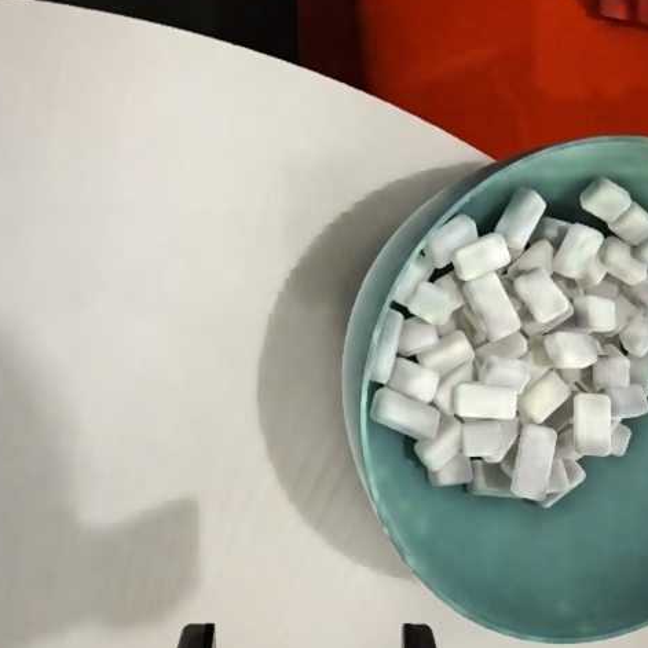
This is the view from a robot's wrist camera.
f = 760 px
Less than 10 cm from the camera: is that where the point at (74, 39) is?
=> Nope.
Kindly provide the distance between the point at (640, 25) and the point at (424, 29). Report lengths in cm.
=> It comes to 20.0 cm.
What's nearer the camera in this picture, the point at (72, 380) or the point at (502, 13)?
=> The nearer one is the point at (72, 380).
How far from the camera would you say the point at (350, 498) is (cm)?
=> About 30.6 cm.
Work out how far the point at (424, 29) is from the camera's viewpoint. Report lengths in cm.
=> The point at (424, 29) sits about 60.2 cm away.
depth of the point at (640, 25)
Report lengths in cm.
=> The depth is 64.6 cm.
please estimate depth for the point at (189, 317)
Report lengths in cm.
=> 27.4 cm.
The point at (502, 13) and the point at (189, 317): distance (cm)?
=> They're about 46.9 cm apart.
